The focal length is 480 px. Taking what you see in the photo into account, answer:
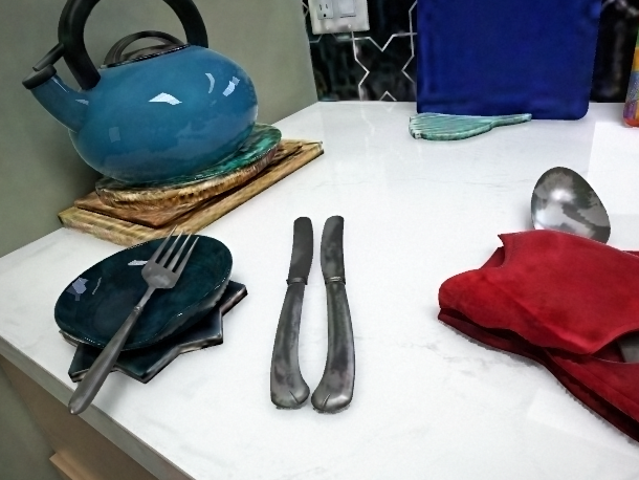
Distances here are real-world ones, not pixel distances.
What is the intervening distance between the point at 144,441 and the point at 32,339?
169 mm

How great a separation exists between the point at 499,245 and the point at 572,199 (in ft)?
0.25

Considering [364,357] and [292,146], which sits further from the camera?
[292,146]

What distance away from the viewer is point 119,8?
1.896 ft

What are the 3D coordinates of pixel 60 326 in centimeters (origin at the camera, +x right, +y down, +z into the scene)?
(-17.2, 5.7, 31.7)

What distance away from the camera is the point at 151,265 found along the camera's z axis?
370mm

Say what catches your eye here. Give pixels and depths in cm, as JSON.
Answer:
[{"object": "round kettle stand", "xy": [137, 195], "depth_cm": 49.2}, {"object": "blue kettle", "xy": [136, 140], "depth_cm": 45.0}, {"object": "table knife", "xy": [335, 391], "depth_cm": 26.4}]

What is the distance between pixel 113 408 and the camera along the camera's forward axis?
29.3 centimetres

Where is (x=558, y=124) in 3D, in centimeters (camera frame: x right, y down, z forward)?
(29.4, -14.2, 58.5)

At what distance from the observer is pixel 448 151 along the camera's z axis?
56.8 centimetres

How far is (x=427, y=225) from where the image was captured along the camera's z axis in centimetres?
42.2

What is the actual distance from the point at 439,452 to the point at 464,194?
288 millimetres

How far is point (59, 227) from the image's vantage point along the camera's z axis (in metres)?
0.57

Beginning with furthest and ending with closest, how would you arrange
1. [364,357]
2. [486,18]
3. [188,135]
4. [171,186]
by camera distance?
[486,18], [171,186], [188,135], [364,357]

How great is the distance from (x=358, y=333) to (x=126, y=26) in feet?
1.64

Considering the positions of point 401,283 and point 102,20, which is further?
point 102,20

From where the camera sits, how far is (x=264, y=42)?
77.2 centimetres

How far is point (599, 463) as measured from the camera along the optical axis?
0.21 m
